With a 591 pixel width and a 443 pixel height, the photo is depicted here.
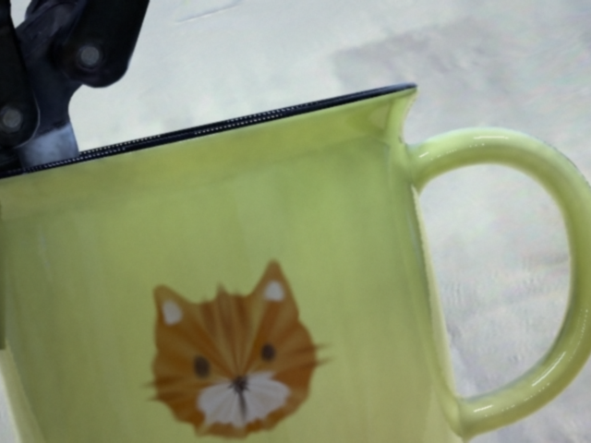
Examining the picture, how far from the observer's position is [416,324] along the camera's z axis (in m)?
0.527

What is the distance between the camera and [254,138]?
503mm

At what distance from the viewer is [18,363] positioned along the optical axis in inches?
20.76

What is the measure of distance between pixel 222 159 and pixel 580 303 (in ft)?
0.288

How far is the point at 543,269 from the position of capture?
0.721 metres

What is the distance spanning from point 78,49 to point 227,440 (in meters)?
0.078

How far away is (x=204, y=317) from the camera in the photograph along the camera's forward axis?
1.659ft

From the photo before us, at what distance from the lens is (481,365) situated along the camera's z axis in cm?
67.3

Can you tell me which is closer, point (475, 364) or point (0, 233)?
point (0, 233)

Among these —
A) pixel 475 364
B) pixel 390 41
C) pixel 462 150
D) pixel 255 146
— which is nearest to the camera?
pixel 255 146

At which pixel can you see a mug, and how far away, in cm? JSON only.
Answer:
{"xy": [270, 318], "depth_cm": 50.7}

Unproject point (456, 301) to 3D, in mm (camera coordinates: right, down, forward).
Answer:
(41, 20, 717)

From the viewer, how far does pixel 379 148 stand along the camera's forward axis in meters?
0.526

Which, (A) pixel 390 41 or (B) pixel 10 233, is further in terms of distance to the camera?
(A) pixel 390 41

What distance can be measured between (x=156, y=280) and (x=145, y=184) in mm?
18

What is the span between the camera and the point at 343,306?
1.683 ft

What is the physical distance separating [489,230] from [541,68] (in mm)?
137

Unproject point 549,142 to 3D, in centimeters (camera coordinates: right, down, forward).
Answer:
(7.4, -2.3, 81.5)
